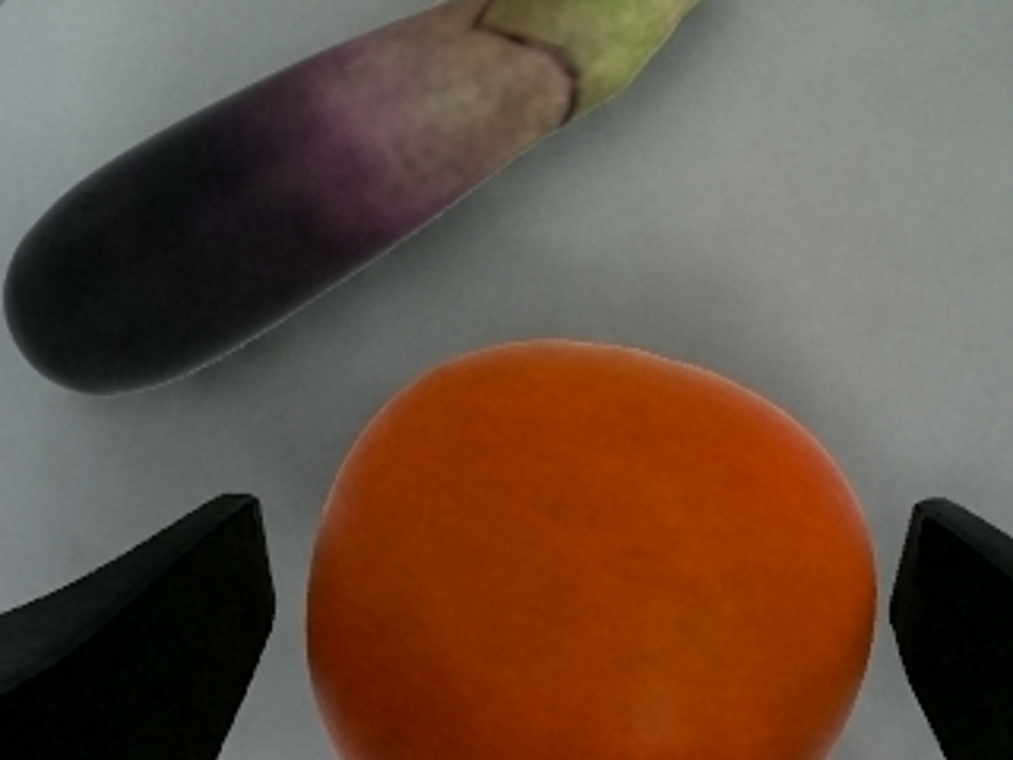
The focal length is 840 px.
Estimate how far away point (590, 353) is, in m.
0.098
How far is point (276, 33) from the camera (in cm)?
18.5
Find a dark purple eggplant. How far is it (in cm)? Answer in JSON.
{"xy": [115, 261], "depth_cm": 13.6}
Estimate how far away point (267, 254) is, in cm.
13.9
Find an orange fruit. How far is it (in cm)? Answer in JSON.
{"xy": [539, 555], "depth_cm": 7.6}
